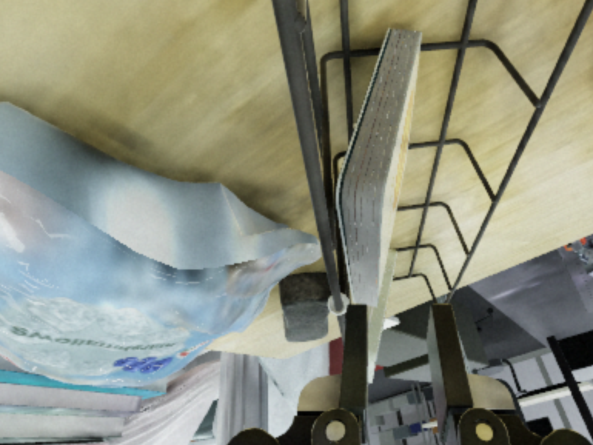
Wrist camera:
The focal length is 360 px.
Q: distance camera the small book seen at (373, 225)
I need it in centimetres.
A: Approx. 11 cm
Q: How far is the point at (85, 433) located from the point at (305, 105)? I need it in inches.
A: Approx. 25 in
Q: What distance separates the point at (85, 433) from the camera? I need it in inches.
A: Approx. 22 in
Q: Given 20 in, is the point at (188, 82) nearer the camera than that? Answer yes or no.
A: Yes
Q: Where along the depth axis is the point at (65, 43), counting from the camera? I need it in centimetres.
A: Approx. 17 cm
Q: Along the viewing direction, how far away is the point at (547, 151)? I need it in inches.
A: Approx. 9 in
